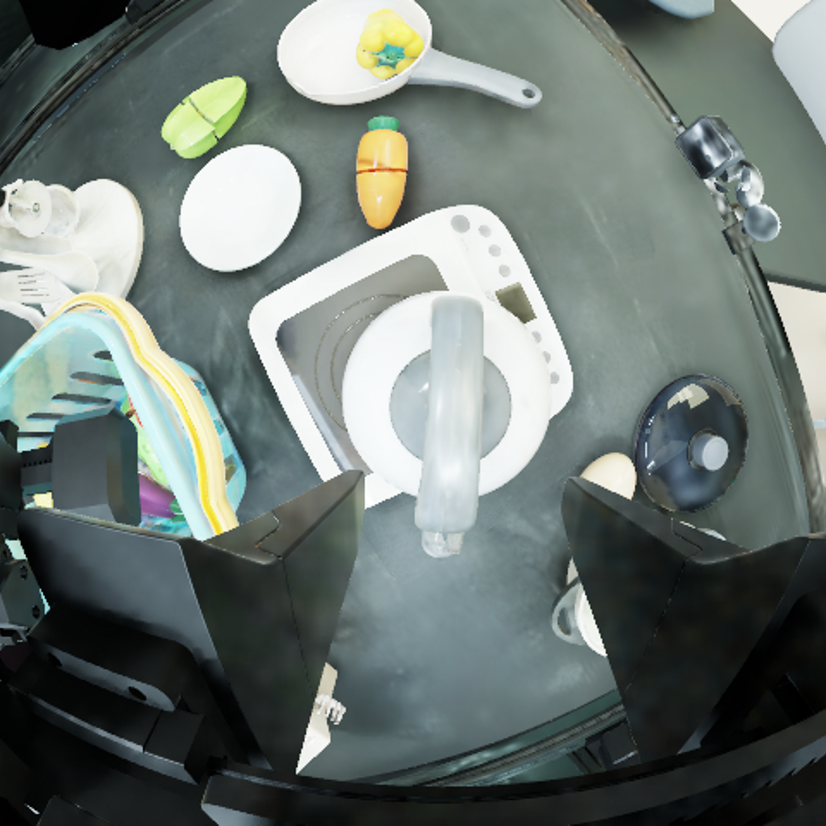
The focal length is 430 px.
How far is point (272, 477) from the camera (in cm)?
30.9
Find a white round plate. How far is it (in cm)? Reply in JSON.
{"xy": [260, 209], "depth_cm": 27.8}
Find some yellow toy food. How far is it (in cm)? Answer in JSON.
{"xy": [376, 35], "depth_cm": 21.7}
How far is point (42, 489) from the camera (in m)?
0.150
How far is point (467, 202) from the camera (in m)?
0.286
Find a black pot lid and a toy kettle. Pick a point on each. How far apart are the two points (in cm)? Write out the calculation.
Black pot lid: pixel (675, 444), depth ≈ 29.9 cm
Toy kettle: pixel (453, 363), depth ≈ 15.2 cm
Gap across the image ≈ 17.8 cm
Depth gap = 29.9 - 15.2 = 14.7 cm
Distance = sqrt(gap across the image^2 + depth gap^2) = sqrt(17.8^2 + 14.7^2) = 23.1 cm
